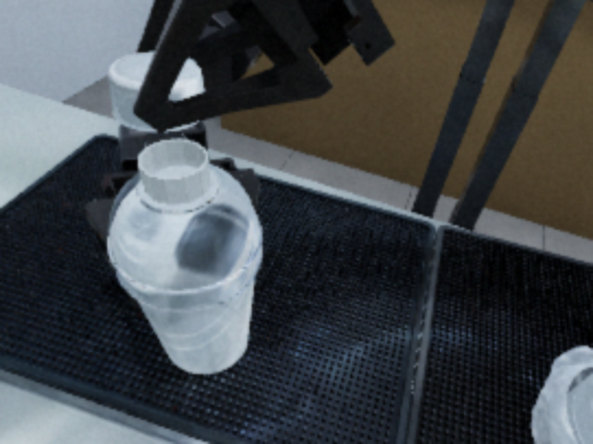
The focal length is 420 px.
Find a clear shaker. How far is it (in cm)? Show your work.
Location: (202, 309)
Edge pixels: (131, 295), (255, 212)
Apparent size = √((255 − 131)² + (295 − 212)²) = 149 px
Real size ≈ 8.7 cm
Depth = focal length × real size ÷ apparent size = 420 × 8.7 ÷ 149 = 24.5 cm
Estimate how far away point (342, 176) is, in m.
1.995
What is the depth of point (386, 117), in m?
1.807
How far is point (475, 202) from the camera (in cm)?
90.6
